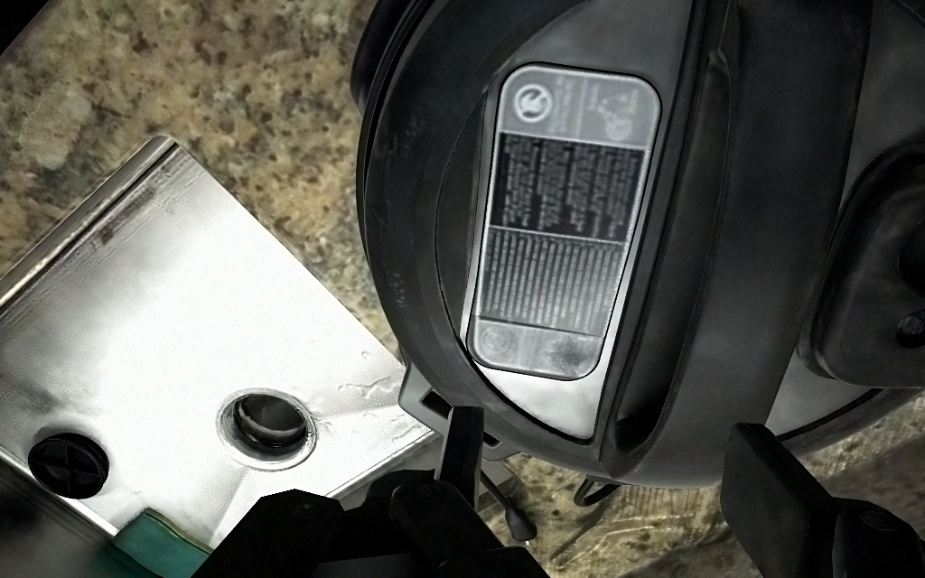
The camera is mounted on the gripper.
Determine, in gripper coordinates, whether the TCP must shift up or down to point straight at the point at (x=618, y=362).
You'd move down.
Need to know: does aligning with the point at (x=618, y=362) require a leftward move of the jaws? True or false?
false
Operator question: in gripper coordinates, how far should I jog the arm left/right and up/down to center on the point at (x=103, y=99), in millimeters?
Go 263 millimeters left and 74 millimeters up.
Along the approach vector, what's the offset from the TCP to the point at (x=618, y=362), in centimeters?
That'd be 8.7 centimeters.
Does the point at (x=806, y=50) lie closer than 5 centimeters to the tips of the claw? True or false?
false
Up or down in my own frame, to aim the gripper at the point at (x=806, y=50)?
It's up in the gripper's frame.
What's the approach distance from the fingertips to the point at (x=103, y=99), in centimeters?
31.7 centimeters or so.
